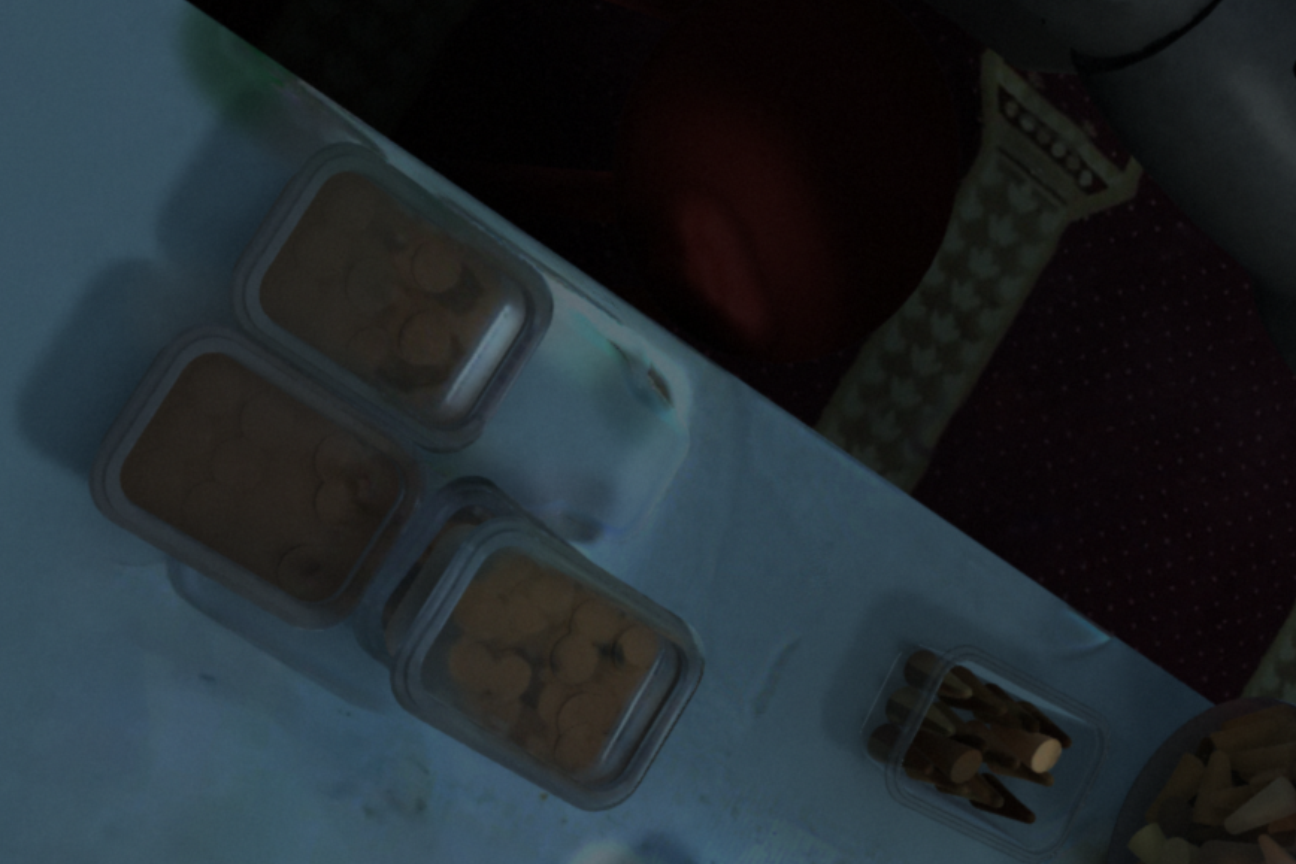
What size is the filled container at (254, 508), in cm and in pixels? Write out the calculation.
Physical size ≈ 11.6 cm
Edges: (128, 397), (386, 559)
Size in the image = √((386 - 128)² + (559 - 397)²) = 305 px
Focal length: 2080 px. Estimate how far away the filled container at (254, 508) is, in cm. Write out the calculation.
Depth = focal length × physical size / size in the image = 2080 × 11.6 / 305 = 79.1 cm
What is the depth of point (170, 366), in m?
0.733
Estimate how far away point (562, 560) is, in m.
0.757
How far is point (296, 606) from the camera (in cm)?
76.5
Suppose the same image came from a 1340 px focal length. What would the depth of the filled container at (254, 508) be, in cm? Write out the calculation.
Depth = focal length × physical size / size in the image = 1340 × 11.6 / 305 = 51.0 cm
